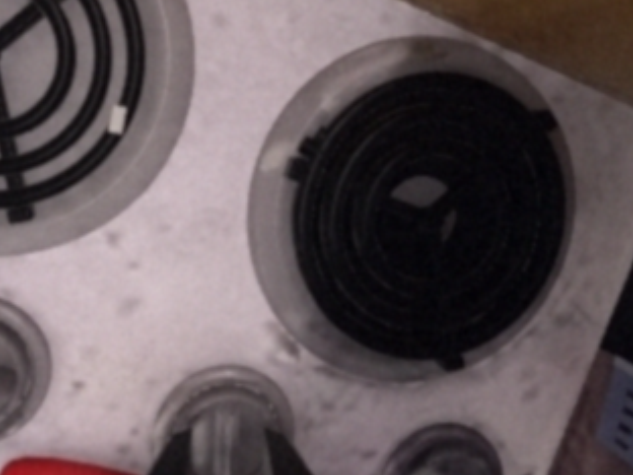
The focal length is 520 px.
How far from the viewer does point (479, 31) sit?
205 millimetres

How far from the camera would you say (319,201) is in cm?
19.8

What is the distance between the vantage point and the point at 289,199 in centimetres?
19.1

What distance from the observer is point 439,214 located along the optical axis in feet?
0.667

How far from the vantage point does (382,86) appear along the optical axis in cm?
18.5

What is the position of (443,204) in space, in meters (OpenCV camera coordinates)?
(0.045, -0.013, 0.204)

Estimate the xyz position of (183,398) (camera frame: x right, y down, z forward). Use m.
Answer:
(-0.050, 0.059, 0.193)

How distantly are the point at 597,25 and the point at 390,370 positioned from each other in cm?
13.8

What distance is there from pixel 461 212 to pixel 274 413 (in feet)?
0.351

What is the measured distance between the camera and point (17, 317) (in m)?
0.167

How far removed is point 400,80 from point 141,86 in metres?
0.090

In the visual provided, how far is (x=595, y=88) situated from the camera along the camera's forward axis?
0.230 m

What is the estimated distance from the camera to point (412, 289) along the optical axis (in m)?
0.204

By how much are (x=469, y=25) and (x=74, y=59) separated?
14.4cm

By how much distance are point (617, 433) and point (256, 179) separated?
0.165 m

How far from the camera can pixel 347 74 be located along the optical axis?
18.8cm

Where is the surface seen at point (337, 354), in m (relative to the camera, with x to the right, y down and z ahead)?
(0.006, 0.044, 0.209)
